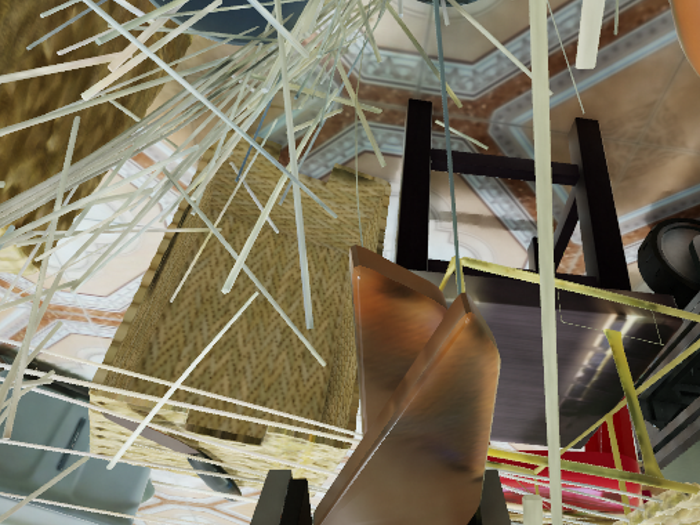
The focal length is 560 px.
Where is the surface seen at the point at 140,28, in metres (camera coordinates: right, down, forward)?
(-0.099, -0.111, 0.278)

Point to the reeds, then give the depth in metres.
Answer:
[8,213], 0.242 metres

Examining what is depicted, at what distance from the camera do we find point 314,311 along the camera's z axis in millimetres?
858

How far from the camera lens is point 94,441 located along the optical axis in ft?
2.009

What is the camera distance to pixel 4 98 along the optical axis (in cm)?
36.0

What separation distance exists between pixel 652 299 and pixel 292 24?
0.390m

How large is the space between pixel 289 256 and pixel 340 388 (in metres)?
0.284

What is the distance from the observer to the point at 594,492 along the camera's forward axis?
810mm

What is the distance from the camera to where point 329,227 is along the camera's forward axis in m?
0.904

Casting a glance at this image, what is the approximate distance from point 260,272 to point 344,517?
804 mm

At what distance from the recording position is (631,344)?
1.657ft

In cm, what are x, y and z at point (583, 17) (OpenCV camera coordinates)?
(3.4, -3.5, 7.8)

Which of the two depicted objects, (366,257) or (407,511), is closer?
(366,257)

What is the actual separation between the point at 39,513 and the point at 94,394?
933mm

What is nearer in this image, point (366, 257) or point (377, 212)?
point (366, 257)

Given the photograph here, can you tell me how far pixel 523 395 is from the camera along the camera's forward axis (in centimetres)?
60.1

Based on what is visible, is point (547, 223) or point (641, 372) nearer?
point (547, 223)

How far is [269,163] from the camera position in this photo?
0.824 m
